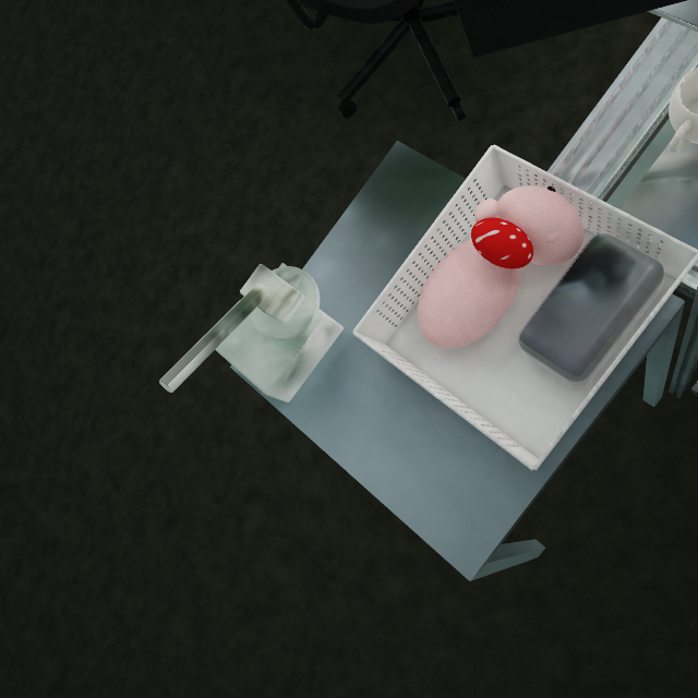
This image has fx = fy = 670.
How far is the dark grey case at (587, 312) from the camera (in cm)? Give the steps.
Actual size ≈ 19.3 cm
Opposite edges: (546, 368), (636, 249)
Size in the image = √((636 − 546)² + (368 − 249)²) = 149 px
Distance from the camera = focal length × actual size ÷ size in the image = 670 × 19.3 ÷ 149 = 86.8 cm
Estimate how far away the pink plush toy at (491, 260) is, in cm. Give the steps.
Actual size ≈ 26.5 cm
Opposite edges: (418, 325), (563, 197)
Size in the image = √((563 − 418)² + (325 − 197)²) = 193 px
Distance from the camera = focal length × actual size ÷ size in the image = 670 × 26.5 ÷ 193 = 92.0 cm
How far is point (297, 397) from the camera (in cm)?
110.2
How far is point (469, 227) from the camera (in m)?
1.057
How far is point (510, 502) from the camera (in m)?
0.935
